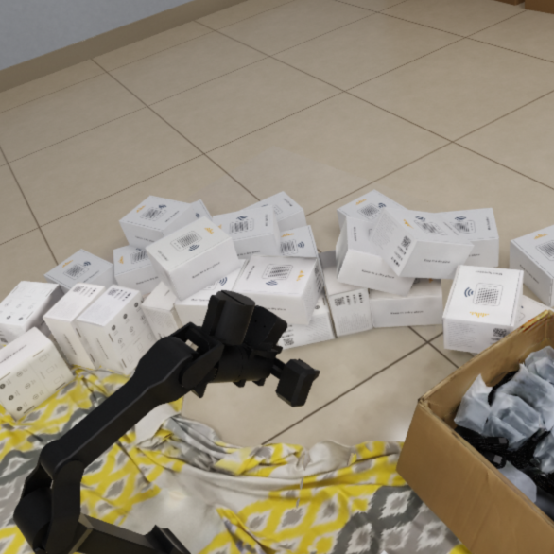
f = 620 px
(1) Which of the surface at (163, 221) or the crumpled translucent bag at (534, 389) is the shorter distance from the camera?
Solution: Comparing how far the surface at (163, 221) and the crumpled translucent bag at (534, 389) are from the camera, the nearer is the crumpled translucent bag at (534, 389).
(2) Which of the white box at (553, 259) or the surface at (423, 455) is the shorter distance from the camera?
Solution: Comparing how far the white box at (553, 259) and the surface at (423, 455) are from the camera, the nearer is the surface at (423, 455).
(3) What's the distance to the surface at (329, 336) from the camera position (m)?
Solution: The surface at (329, 336) has a depth from the camera of 1.43 metres.
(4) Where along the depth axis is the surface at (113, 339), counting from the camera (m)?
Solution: The distance between the lens and the surface at (113, 339) is 1.43 metres.
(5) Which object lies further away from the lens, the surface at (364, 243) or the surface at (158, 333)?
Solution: Out of the surface at (364, 243) and the surface at (158, 333), the one further from the camera is the surface at (158, 333).
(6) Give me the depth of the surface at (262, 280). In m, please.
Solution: From the look of it, the surface at (262, 280) is 1.38 metres from the camera.
